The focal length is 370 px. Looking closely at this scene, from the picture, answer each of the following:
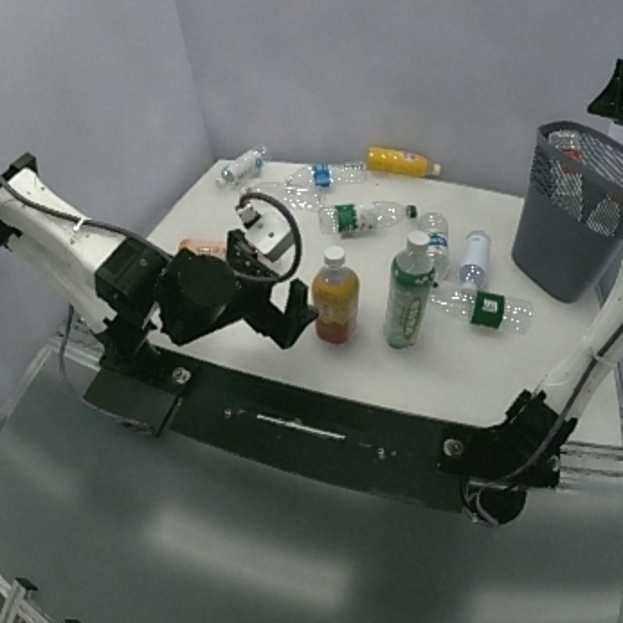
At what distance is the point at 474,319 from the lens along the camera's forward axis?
0.61m

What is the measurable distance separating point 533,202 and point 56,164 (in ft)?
3.17

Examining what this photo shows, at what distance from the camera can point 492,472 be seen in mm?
453

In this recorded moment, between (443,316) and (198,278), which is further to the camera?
(443,316)

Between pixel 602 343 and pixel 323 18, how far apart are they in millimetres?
913

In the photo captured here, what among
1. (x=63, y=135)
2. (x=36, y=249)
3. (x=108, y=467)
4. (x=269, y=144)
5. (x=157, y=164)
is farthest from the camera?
(x=269, y=144)

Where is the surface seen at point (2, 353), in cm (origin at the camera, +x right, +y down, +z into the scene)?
(-62.2, 9.2, 56.4)

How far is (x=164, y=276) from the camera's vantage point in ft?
1.04

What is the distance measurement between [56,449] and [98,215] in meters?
0.54

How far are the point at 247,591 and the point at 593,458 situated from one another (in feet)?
1.85

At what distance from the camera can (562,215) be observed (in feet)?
1.80

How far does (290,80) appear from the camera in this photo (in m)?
0.89

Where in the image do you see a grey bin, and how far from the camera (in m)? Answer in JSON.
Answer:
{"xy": [546, 234], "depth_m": 0.607}

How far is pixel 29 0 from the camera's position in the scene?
37.4cm

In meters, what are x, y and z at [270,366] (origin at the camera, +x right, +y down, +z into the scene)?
(-0.068, 0.093, 0.619)

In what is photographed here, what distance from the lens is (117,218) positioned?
32.71 inches

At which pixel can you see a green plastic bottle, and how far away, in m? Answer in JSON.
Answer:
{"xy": [400, 316], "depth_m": 0.550}

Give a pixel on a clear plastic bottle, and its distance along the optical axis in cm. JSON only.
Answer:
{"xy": [317, 177], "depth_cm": 91.7}

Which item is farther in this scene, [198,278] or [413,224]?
[413,224]

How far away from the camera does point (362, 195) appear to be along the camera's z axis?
3.052 feet
